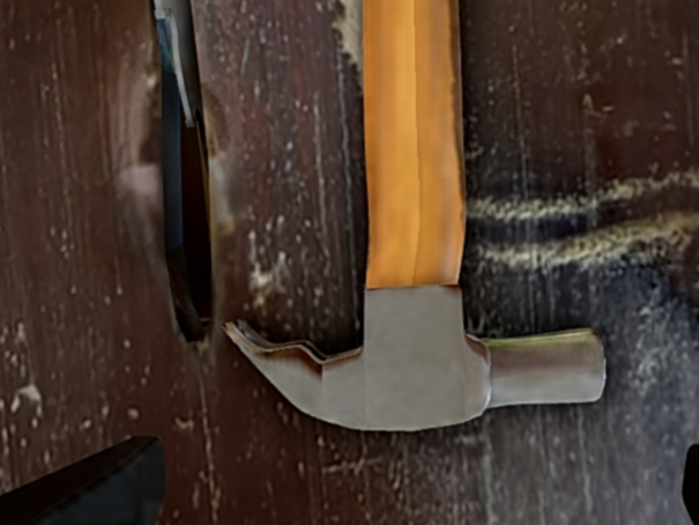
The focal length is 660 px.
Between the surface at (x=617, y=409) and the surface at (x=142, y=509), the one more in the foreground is the surface at (x=142, y=509).
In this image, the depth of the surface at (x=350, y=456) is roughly 24 centimeters.
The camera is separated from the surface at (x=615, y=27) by 23 centimeters.
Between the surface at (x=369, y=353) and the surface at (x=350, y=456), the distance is 5 centimeters.
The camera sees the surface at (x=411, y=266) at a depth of 21 centimeters.
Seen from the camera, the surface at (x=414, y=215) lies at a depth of 21 centimeters.
